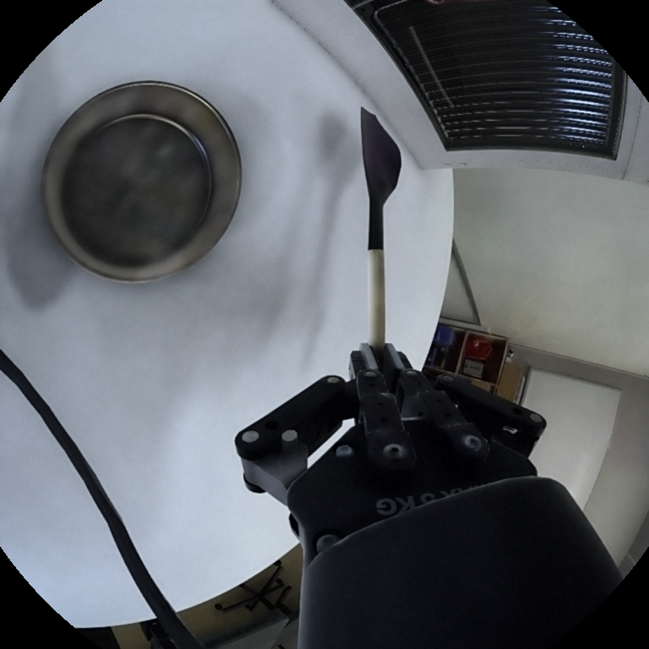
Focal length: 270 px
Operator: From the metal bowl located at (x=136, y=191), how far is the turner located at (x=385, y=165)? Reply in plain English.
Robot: Looks like 6.4 inches.
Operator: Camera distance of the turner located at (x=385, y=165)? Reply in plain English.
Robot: The camera is 6.7 inches from the turner located at (x=385, y=165).
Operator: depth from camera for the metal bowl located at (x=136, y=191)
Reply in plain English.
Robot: 3.8 inches or so.
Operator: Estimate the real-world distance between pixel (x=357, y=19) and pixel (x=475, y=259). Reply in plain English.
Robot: About 41.5 inches apart.
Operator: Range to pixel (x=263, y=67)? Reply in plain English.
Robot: Pixel (x=263, y=67) sits about 4.9 inches away.
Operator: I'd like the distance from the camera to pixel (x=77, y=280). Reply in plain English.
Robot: 3.4 inches.
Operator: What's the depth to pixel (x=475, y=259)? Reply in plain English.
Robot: It's roughly 38.6 inches from the lens.
